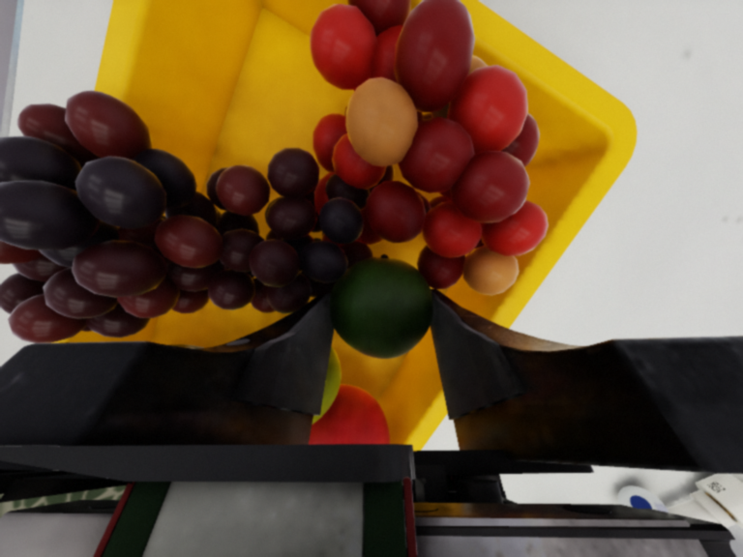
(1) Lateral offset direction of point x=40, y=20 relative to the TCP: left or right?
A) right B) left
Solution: B
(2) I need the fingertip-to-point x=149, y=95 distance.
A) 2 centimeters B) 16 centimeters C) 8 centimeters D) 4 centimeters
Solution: B
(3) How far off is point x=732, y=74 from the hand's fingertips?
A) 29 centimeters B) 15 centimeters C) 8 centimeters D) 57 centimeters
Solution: A
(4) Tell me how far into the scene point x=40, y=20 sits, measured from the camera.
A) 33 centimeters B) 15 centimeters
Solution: B
